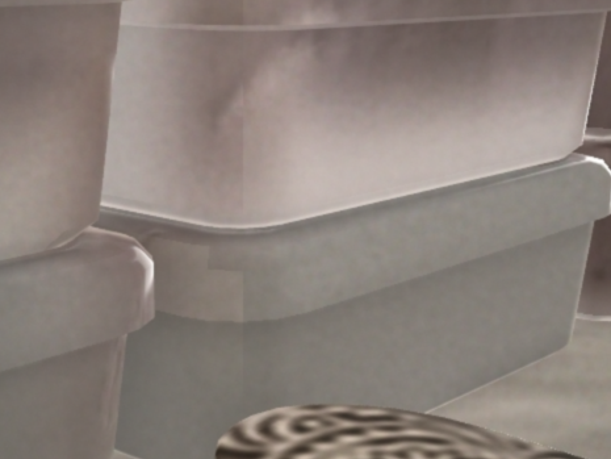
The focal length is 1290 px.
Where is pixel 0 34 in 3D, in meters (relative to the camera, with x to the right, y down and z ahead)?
(-0.038, -0.024, 0.161)

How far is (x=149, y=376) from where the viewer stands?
0.21 m

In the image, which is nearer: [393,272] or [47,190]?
[47,190]

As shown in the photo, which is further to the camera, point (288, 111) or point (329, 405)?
point (288, 111)

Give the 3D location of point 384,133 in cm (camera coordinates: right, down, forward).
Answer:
(1.3, -1.6, 21.9)

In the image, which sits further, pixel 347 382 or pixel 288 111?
pixel 347 382

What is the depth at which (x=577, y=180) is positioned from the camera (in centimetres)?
26.7

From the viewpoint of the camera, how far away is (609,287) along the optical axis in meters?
0.31

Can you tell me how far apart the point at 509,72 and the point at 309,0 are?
67 mm

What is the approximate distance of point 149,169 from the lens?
0.21 meters

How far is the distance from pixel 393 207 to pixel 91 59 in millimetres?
70

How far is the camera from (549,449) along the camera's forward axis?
15.3cm

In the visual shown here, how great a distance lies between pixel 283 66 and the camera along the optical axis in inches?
7.68

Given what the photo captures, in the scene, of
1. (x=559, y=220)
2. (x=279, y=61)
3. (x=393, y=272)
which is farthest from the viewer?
(x=559, y=220)

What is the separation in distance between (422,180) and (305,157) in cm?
3.5

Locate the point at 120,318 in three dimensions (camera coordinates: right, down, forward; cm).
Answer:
(-2.6, 1.2, 18.0)

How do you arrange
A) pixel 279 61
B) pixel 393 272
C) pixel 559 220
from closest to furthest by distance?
pixel 279 61, pixel 393 272, pixel 559 220

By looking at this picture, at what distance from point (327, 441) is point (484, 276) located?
0.327 feet

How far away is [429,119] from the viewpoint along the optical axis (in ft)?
0.75

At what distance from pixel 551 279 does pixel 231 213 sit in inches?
3.76

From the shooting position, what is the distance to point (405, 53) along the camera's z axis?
0.715ft

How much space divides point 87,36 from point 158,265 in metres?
0.04

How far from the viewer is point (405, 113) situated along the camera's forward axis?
0.22m
